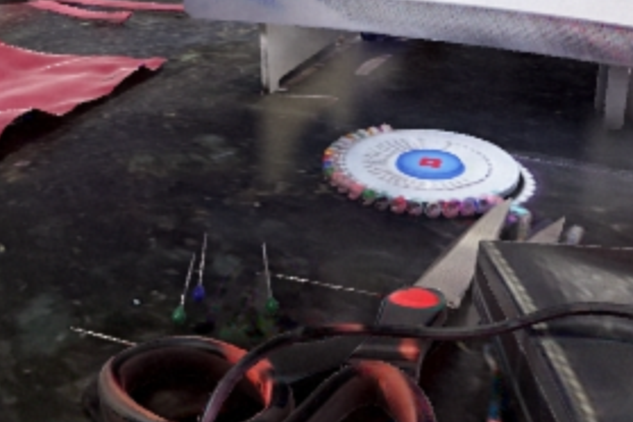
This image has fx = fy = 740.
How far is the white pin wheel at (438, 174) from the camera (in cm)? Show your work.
Actual size ≈ 7.7 cm
Opposite edges: (322, 163), (516, 182)
Size in the image = √((516 − 322)² + (182 − 163)²) = 195 px
Depth = focal length × actual size ÷ size in the image = 740 × 7.7 ÷ 195 = 29.2 cm
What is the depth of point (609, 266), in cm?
17.9
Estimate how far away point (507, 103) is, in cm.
36.3
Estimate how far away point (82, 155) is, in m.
0.328
